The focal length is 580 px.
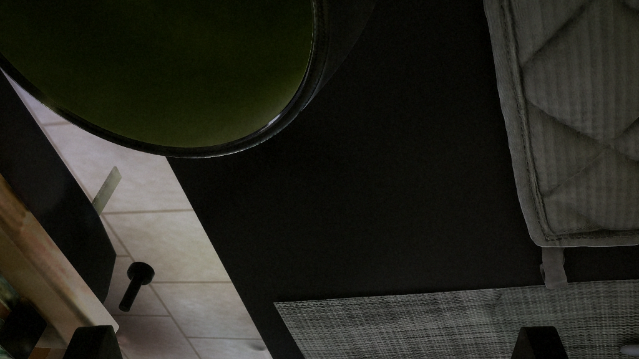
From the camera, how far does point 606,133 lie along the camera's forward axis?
24.5cm

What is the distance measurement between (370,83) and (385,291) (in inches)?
6.11

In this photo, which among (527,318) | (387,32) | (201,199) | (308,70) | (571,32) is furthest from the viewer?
(527,318)

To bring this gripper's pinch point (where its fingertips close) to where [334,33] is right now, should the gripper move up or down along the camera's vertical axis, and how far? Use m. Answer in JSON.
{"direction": "up", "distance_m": 0.062}

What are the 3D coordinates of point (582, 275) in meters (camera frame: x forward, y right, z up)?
(0.323, 0.146, -0.053)

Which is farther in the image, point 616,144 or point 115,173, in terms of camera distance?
point 115,173

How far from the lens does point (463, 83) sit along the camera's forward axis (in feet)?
0.823

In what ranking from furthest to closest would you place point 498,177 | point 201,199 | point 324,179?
point 201,199 > point 324,179 > point 498,177

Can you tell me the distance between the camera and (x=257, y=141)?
0.482ft

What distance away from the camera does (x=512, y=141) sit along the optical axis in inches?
10.10

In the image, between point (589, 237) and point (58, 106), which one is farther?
point (589, 237)

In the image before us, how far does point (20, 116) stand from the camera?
0.457 meters

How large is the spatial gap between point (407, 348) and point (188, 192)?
7.30 inches

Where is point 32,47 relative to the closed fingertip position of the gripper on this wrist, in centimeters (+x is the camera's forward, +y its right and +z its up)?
(1.5, -7.4, 6.5)

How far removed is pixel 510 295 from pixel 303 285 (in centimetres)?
12.7

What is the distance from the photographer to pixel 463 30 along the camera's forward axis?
0.234m

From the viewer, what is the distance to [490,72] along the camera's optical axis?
0.245 meters

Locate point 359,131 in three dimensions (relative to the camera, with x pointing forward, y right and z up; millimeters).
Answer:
(279, 19, 23)

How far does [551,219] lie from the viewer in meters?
0.283

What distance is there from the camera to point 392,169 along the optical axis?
292mm

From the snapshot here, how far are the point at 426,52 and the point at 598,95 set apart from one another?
7.0 centimetres

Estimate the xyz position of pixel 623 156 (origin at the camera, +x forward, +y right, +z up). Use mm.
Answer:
(253, 132, 10)

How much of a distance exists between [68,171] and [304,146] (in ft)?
0.998

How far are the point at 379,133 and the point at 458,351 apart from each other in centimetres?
19.2

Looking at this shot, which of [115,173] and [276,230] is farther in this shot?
[115,173]

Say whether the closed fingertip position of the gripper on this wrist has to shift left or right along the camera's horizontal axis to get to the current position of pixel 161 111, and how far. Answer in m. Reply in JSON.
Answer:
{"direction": "left", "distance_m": 0.045}

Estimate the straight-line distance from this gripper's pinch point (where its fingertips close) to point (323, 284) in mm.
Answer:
235
